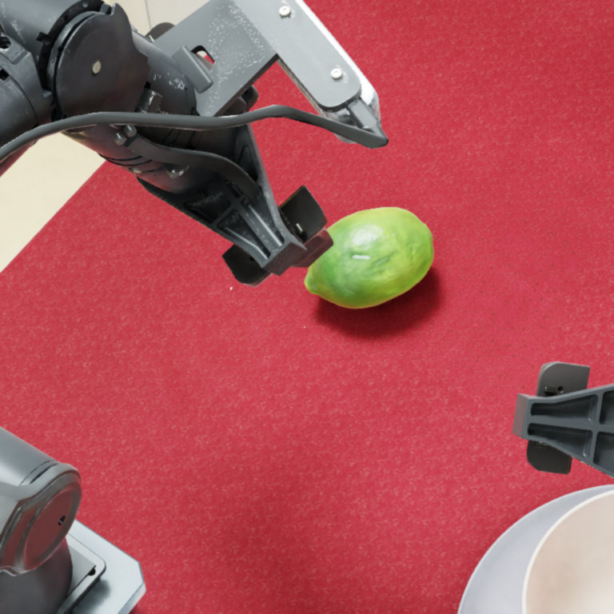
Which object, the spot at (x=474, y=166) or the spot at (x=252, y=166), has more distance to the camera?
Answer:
spot at (x=474, y=166)
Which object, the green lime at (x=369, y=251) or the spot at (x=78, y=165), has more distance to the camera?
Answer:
spot at (x=78, y=165)
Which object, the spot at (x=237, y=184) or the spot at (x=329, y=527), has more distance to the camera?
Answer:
spot at (x=329, y=527)
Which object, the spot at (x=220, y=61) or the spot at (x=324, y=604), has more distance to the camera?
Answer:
spot at (x=324, y=604)
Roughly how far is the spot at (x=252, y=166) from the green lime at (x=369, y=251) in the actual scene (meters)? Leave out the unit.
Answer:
0.29
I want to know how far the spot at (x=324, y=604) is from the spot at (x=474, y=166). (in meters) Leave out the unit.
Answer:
0.33
